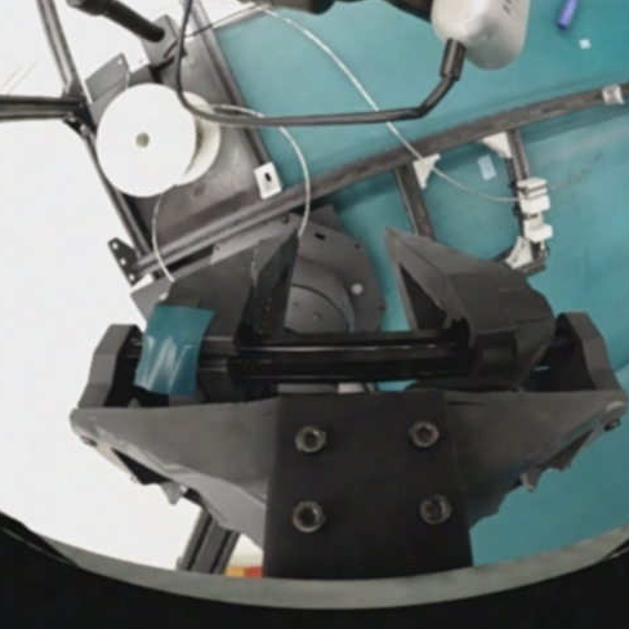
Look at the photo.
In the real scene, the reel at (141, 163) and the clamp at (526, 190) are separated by 37.2 centimeters, point to point.
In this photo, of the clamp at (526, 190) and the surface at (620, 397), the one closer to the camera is the surface at (620, 397).
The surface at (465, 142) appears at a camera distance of 29.1 centimeters.
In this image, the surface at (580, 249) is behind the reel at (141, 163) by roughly 11.3 centimeters.
